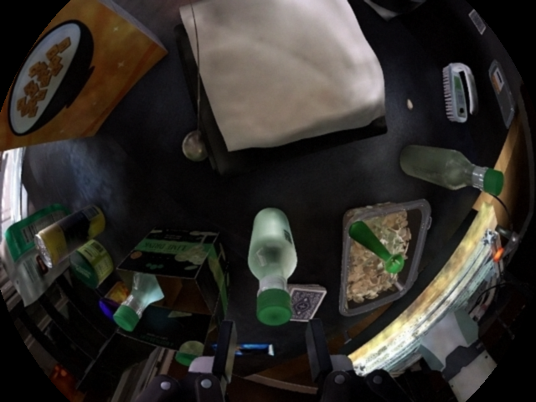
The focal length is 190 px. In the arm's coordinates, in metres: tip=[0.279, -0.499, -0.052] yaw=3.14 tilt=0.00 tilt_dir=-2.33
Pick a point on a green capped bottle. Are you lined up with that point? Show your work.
Green capped bottle: pixel (267, 244)
Going straight down, the gripper lands at: (271, 314)
Error right in the image ≈ -0.002 m
Error up in the image ≈ 0.019 m
Image right, in the arm's axes = (cos(yaw), sin(yaw)) = (cos(3.14), sin(3.14)) = (-1.000, 0.002)
Image up, in the arm's axes = (-sin(yaw), cos(yaw)) = (-0.002, -1.000)
Move = error right · image right + error up · image up = -0.002 · (-1.000, 0.002) + 0.019 · (-0.002, -1.000) = (0.002, -0.019) m
Target = tip + move = (0.279, -0.499) + (0.002, -0.019) = (0.281, -0.518) m
Distance to move = √(0.002² + (-0.019)²) = 0.019 m
Lined up (within 0.02 m)? 0.019 < 0.02, so yes
